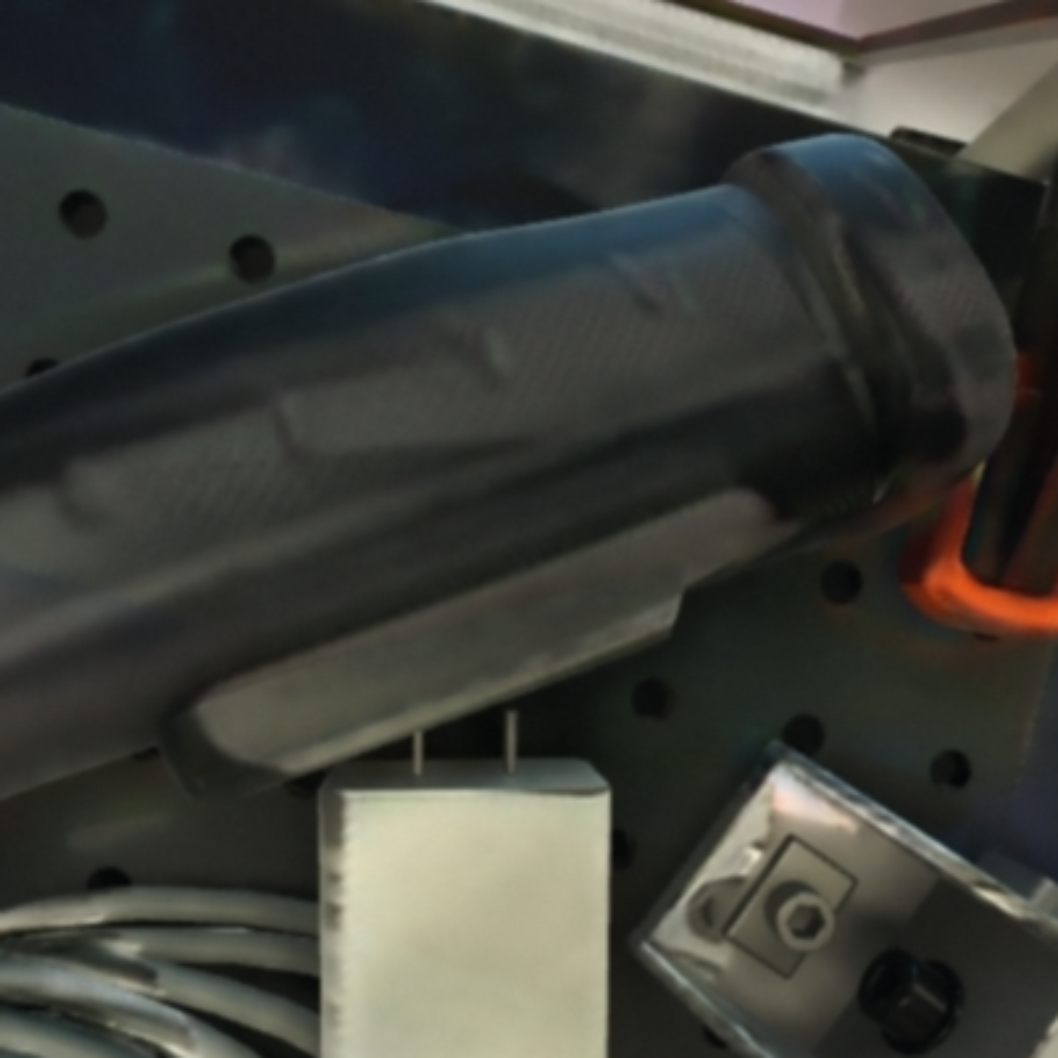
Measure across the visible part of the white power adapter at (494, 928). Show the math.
Actual size ~ 3.6 cm
Edge pixels: (321, 930), (607, 927)
Size in pixels = sqrt((607 - 321)**2 + (930 - 927)**2) = 286 px
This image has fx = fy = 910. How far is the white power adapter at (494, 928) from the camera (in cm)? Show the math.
Depth = focal length * actual size / size in pixels = 910 * 3.6 / 286 = 11.5 cm
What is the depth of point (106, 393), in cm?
9.2
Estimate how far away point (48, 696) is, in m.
0.090
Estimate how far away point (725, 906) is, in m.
0.138
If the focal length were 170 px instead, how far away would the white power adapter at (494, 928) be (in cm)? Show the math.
Depth = focal length * actual size / size in pixels = 170 * 3.6 / 286 = 2.1 cm
